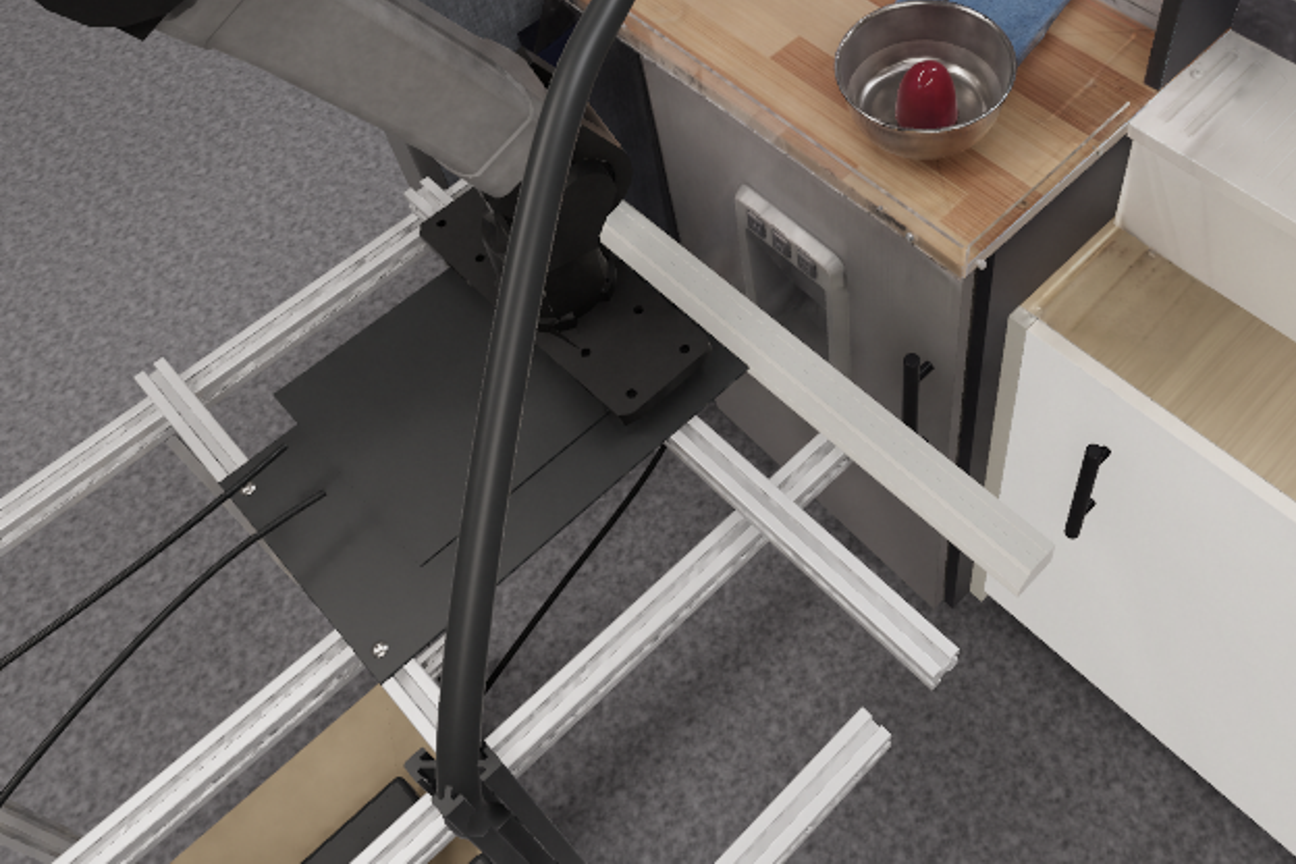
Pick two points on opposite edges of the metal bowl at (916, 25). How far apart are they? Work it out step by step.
Actual size: about 11.6 cm
Opposite edges: (851, 114), (1007, 36)
Size in pixels = sqrt((1007 - 851)^2 + (114 - 36)^2) = 174 px
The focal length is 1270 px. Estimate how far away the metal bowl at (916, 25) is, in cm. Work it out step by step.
Depth = focal length * actual size / size in pixels = 1270 * 11.6 / 174 = 84.7 cm
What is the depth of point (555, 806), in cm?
116.5
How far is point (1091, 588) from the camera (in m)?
1.05
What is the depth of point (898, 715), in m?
1.20
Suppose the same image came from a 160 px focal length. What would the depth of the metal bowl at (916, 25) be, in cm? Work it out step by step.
Depth = focal length * actual size / size in pixels = 160 * 11.6 / 174 = 10.7 cm
